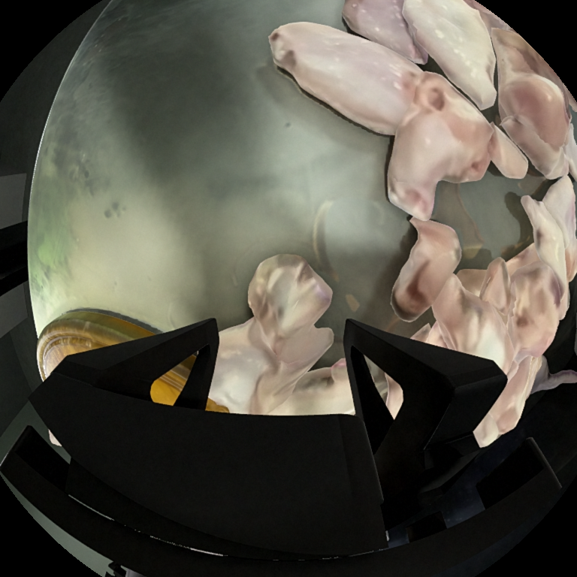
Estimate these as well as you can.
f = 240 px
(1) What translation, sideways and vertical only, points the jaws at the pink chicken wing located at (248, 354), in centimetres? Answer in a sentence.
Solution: The offset is 1.9 cm to the left and 2.2 cm down.
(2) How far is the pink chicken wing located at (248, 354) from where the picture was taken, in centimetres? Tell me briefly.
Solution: Looks like 12.9 cm.
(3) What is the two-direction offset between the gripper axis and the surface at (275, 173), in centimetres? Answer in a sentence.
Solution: Move the gripper 0.2 cm to the left and 7.3 cm up.
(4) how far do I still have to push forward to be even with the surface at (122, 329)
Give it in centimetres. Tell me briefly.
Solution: 0.6 cm or so.
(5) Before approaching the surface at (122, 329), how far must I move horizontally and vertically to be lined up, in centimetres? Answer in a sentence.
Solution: The move is 10.2 cm to the left and 0.9 cm down.
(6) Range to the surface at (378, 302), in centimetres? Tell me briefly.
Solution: 13.0 cm or so.
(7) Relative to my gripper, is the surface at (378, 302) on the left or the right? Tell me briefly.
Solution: I'd say right.
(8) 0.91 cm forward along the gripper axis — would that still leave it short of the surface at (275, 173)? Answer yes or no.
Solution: yes
